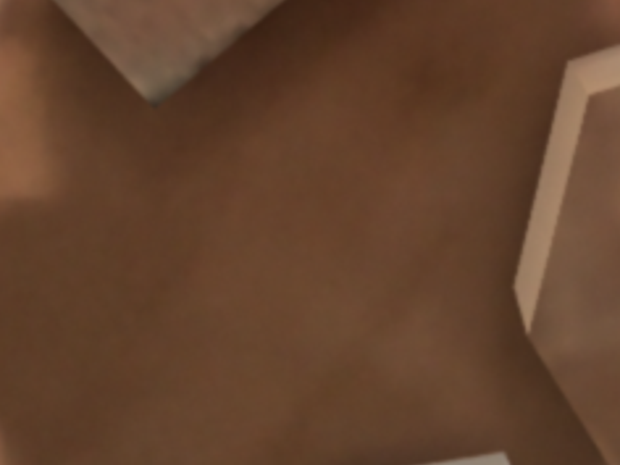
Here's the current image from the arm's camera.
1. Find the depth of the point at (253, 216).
128mm.
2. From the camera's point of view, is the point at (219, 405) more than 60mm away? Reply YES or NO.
YES.
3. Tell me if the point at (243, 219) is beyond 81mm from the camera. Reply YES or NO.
YES.
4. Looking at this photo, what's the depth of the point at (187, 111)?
122mm.
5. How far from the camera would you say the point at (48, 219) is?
129mm.
